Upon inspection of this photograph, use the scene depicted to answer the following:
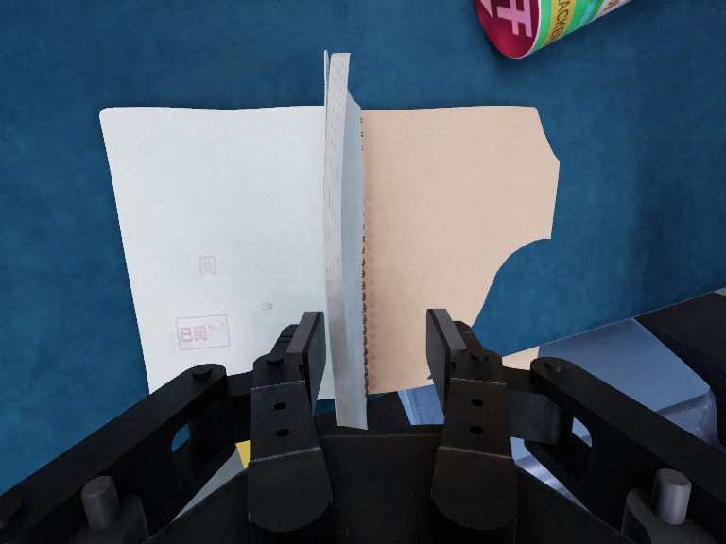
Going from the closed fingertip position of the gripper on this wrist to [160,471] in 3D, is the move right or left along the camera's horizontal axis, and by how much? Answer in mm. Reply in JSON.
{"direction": "left", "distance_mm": 49}

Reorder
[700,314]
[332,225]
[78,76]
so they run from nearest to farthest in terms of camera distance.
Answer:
[332,225]
[78,76]
[700,314]

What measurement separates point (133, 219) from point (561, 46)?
30.0cm

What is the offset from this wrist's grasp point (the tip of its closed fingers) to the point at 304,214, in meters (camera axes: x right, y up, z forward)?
(-0.043, 0.063, 0.122)

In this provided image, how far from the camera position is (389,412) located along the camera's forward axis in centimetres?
53.4

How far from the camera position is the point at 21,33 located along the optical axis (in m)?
0.23

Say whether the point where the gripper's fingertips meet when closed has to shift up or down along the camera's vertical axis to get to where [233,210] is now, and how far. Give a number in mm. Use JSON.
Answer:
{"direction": "up", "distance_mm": 65}

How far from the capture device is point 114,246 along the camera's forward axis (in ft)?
0.88

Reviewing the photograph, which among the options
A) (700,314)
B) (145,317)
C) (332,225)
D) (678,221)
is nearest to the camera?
(332,225)

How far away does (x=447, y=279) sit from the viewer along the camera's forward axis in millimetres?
306

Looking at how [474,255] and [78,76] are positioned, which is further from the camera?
[474,255]

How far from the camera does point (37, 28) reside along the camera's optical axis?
0.23 m

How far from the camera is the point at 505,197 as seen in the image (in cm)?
29.6

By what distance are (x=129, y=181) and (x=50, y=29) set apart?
8.9cm

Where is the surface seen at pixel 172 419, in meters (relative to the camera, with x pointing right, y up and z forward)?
(-0.042, -0.033, 0.093)

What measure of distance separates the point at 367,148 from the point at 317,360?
174mm

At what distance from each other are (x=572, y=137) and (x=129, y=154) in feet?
0.96

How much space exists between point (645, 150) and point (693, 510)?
307mm

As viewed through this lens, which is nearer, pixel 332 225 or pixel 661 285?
pixel 332 225

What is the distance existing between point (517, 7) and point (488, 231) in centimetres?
13.7

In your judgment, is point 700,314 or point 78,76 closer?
point 78,76

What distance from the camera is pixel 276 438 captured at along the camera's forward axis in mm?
77

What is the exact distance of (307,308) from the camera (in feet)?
0.97

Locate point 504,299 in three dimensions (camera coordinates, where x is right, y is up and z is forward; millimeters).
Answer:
(108, -21, 321)

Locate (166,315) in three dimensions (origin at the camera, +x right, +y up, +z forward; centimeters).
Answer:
(-13.2, -3.0, 28.2)

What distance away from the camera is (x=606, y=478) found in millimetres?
88

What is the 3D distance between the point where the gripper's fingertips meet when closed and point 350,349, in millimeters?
12
